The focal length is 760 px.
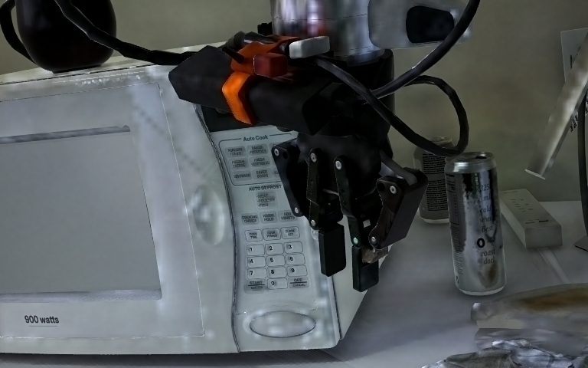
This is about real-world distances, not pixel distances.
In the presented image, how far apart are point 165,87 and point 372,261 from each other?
0.901ft

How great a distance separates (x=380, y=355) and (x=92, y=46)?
442mm

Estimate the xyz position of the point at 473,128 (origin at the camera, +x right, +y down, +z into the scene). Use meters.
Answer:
(0.287, -0.089, 1.223)

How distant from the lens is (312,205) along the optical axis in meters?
0.572

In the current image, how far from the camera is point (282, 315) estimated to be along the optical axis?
2.429 feet

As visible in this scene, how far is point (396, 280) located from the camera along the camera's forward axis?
0.942 meters

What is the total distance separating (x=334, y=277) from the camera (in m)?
0.752

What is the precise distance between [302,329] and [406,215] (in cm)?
26.1

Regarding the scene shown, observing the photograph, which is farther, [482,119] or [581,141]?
[482,119]

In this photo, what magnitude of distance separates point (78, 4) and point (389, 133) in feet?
2.002

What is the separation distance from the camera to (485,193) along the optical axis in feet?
2.723

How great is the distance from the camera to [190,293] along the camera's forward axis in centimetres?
75.4

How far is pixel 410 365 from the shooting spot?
0.721 meters

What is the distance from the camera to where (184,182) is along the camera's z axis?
2.375 ft

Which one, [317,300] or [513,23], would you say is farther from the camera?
[513,23]

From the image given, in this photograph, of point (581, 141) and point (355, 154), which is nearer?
point (355, 154)

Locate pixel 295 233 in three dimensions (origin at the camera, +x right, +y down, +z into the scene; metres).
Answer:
(0.001, 0.046, 0.717)
